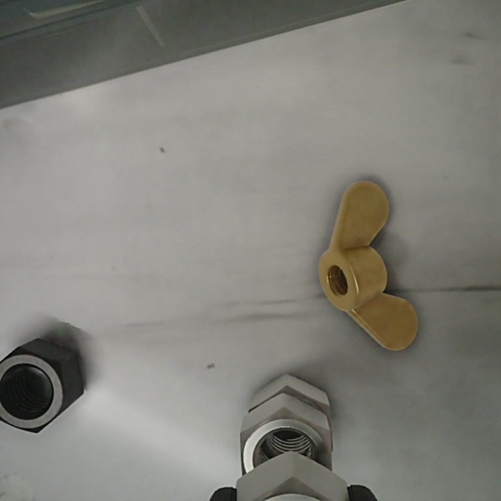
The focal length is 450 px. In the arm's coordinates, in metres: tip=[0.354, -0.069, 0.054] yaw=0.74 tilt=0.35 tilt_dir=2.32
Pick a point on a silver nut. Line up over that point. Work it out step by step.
Silver nut: pixel (312, 426)
Where the gripper would land: (287, 420)
Offset right in the picture ~ 0.006 m
Offset up in the picture ~ 0.009 m
Picture right, in the arm's axes = (cos(yaw), sin(yaw)) = (cos(0.74), sin(0.74)) = (0.738, 0.674)
Picture up, in the arm's axes = (-sin(yaw), cos(yaw)) = (-0.674, 0.738)
Move = offset right * picture right + offset up * picture up = 0.006 * (0.738, 0.674) + 0.009 * (-0.674, 0.738) = (-0.002, 0.011) m
Target = tip + move = (0.354, -0.069) + (-0.002, 0.011) = (0.352, -0.058) m
Length of the move = sqrt((-0.002)**2 + 0.011**2) = 0.011 m
Already lined up (within 0.02 m)? 0.011 < 0.02, so yes
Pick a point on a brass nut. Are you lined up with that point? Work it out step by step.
Brass nut: pixel (357, 284)
Where the gripper would land: (287, 420)
Offset right in the picture ~ 0.018 m
Offset up in the picture ~ 0.045 m
Picture right, in the arm's axes = (cos(yaw), sin(yaw)) = (cos(0.74), sin(0.74)) = (0.738, 0.674)
Picture up, in the arm's axes = (-sin(yaw), cos(yaw)) = (-0.674, 0.738)
Move = offset right * picture right + offset up * picture up = 0.018 * (0.738, 0.674) + 0.045 * (-0.674, 0.738) = (-0.017, 0.045) m
Target = tip + move = (0.354, -0.069) + (-0.017, 0.045) = (0.337, -0.024) m
Length of the move = sqrt((-0.017)**2 + 0.045**2) = 0.048 m
Lined up (within 0.02 m)? 0.048 >= 0.02, so no
